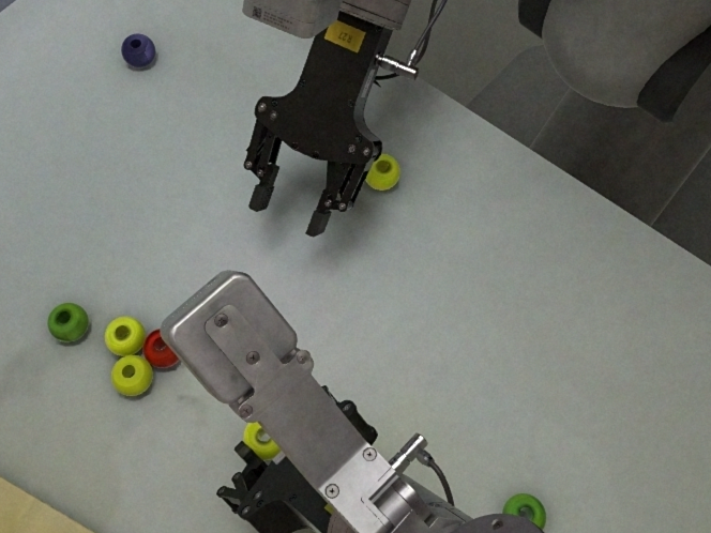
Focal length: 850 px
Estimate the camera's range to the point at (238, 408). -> about 34.3 centimetres
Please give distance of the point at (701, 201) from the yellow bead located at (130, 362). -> about 88.5 centimetres
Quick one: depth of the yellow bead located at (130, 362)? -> about 59.8 centimetres
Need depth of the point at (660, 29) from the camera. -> about 58.5 centimetres
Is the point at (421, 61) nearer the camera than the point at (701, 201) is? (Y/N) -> N
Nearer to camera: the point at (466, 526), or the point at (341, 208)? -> the point at (466, 526)
